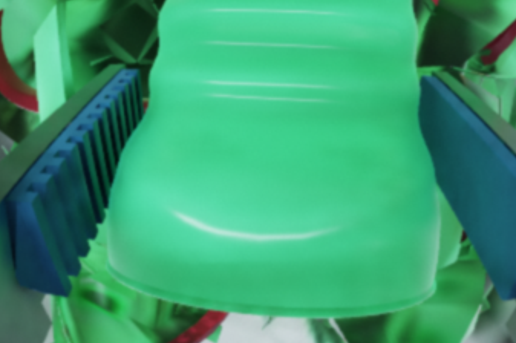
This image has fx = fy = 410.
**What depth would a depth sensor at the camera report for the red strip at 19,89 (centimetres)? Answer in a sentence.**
Its depth is about 12.1 cm.

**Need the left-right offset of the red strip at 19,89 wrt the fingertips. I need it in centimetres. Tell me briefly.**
8.7 cm left.

